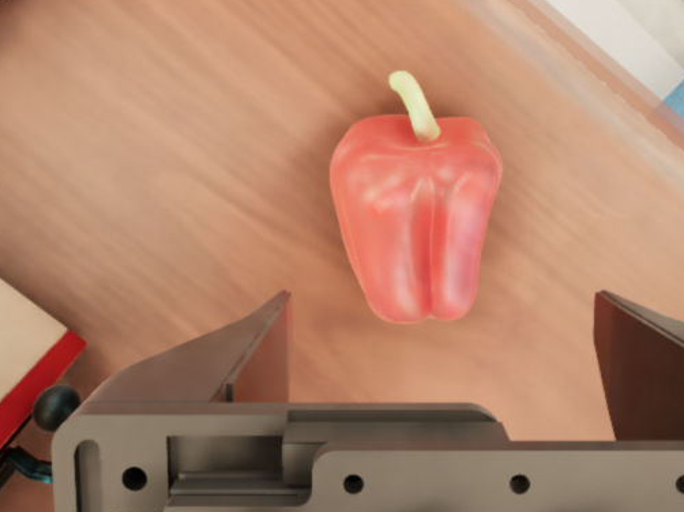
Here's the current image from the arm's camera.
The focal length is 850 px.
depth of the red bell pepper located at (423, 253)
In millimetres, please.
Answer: 242 mm
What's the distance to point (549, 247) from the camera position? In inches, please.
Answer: 11.3 in
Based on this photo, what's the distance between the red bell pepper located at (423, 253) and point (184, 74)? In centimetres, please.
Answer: 9.9 cm
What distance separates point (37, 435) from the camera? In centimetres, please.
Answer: 31.2 cm
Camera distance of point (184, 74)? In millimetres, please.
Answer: 273 mm
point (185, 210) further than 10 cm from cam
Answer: yes
